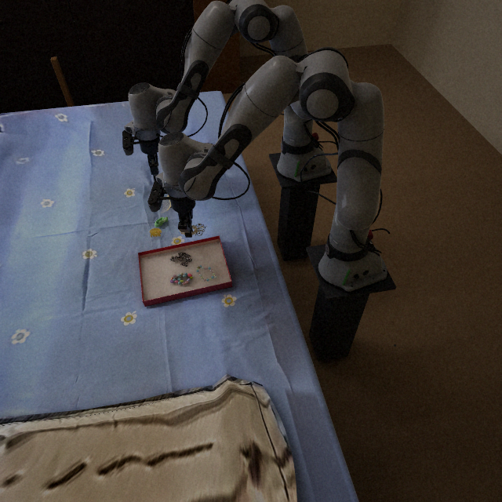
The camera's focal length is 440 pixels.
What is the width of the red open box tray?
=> 0.9 feet
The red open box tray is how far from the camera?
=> 4.6 feet
